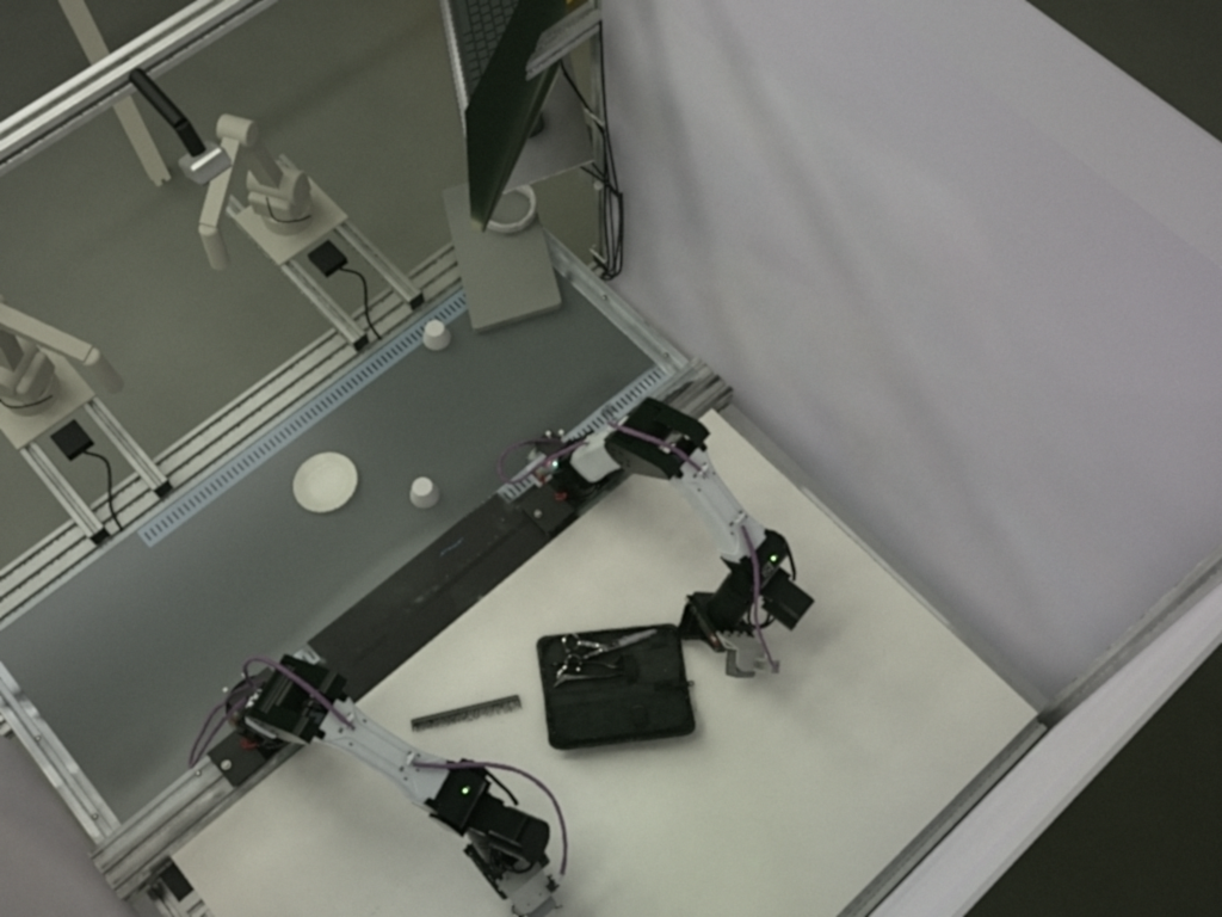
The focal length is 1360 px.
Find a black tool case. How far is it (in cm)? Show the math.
Pixel: (659, 687)
Edges: (543, 694), (687, 677)
Apparent size = √((687 − 543)² + (694 − 677)²) = 145 px
True size ≈ 22.4 cm
Distance = focal length × true size / apparent size = 1360 × 22.4 / 145 = 210.1 cm
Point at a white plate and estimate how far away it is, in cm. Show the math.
Pixel: (313, 488)
Edges: (293, 482), (356, 482)
Apparent size = 356 − 293 = 63 px
True size ≈ 10.8 cm
Distance = focal length × true size / apparent size = 1360 × 10.8 / 63 = 233.1 cm
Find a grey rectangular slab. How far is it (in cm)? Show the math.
Pixel: (523, 290)
Edges: (457, 261), (545, 239)
Apparent size = √((545 − 457)² + (261 − 239)²) = 91 px
True size ≈ 16.2 cm
Distance = focal length × true size / apparent size = 1360 × 16.2 / 91 = 242.1 cm
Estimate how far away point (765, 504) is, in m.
2.23
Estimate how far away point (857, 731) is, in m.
2.07
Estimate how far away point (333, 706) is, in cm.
167.0
